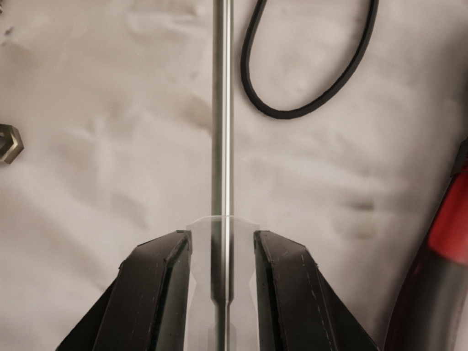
Question: How far forward must the end effector still travel before its fingertips draw even with the metal hex nut?
Answer: 6.6 centimeters

Question: side-to-side offset of the metal hex nut from fingertips
Answer: left 7.5 centimeters

